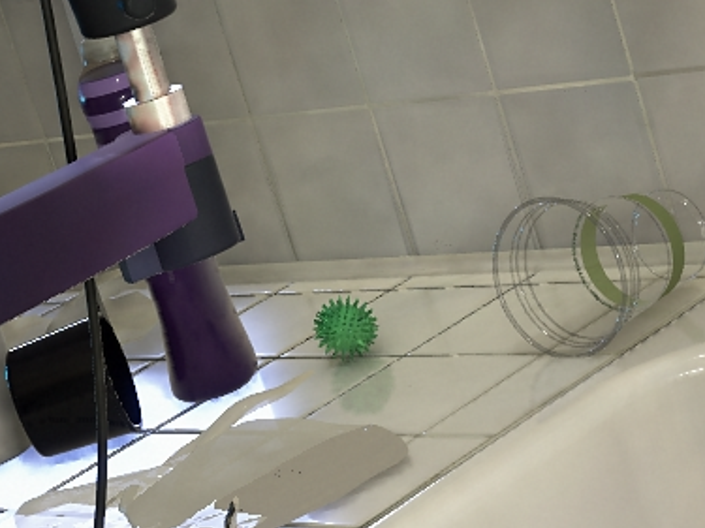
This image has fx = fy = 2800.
(1) What's the straight distance from the purple soap bottle @ [200, 299] over to the green spiky ball @ [341, 337] (metres)? A rough figure will do.
Solution: Approx. 0.1 metres.
(2) Estimate depth: the green spiky ball @ [341, 337]. Measure in metres. A rough figure will do.
Solution: Approx. 1.7 metres.
(3) what is distance of the clear cup @ [570, 307] to the camera
Measure in metres. A rough figure will do.
Solution: Approx. 1.6 metres.
(4) For point [76, 442] and point [70, 49], which is farther from the camera?
Solution: Point [70, 49].
(5) Distance of the purple soap bottle @ [200, 299] from the lens (metres)? A rough figure will do.
Solution: Approx. 1.7 metres.
(6) depth of point [375, 247]
Measure in metres. A rough figure will do.
Solution: Approx. 1.9 metres.
(7) In terms of distance to the camera, which is greater: point [438, 47] or point [12, 149]?
Solution: Point [12, 149].
(8) More than 0.7 metres between the camera and point [343, 155]? True or false?
Solution: True.
